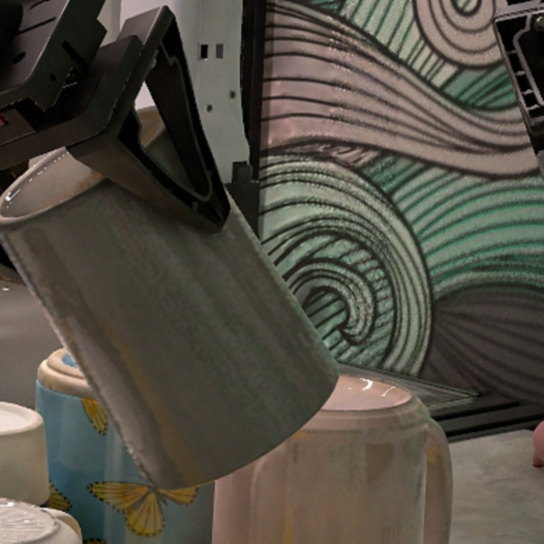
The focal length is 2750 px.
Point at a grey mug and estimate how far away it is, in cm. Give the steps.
Pixel: (134, 307)
Edge pixels: (71, 357), (259, 242)
Apparent span = √((259 - 71)² + (357 - 242)²) = 220 px
Real span ≈ 7.7 cm
Distance from the camera = focal length · real span / apparent span = 2750 · 7.7 / 220 = 96.2 cm
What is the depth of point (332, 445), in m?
1.07
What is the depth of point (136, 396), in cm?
95.5
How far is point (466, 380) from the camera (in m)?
1.70
